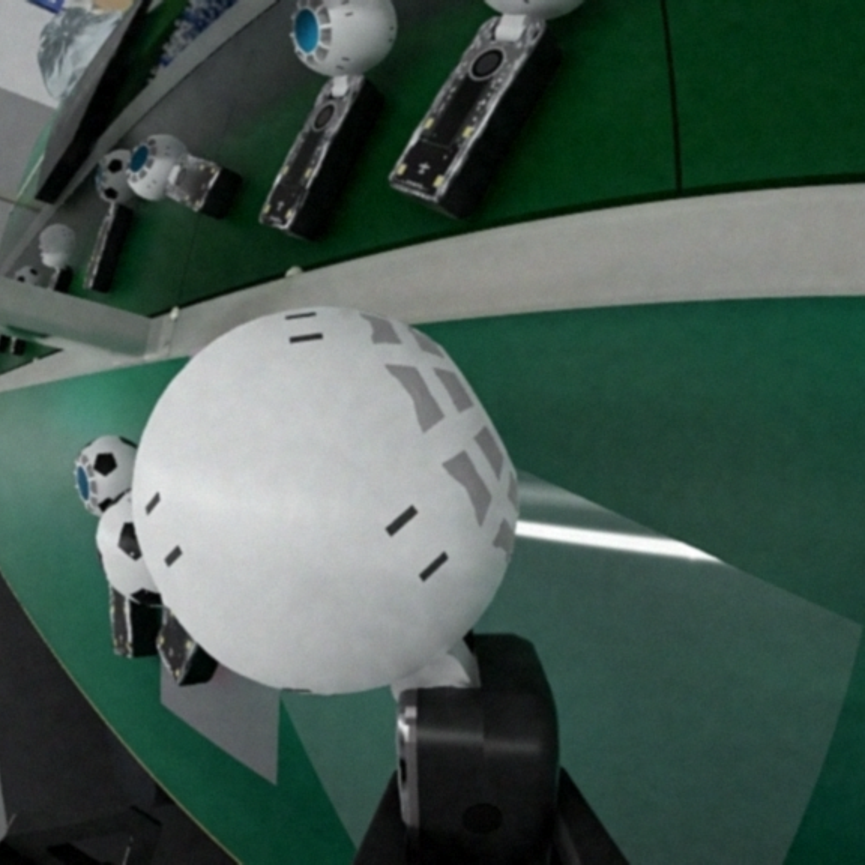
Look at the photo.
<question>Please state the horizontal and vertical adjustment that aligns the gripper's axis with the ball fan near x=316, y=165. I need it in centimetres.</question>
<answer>left by 8.0, up by 12.8</answer>
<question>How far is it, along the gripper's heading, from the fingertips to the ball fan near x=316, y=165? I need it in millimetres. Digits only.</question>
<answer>275</answer>
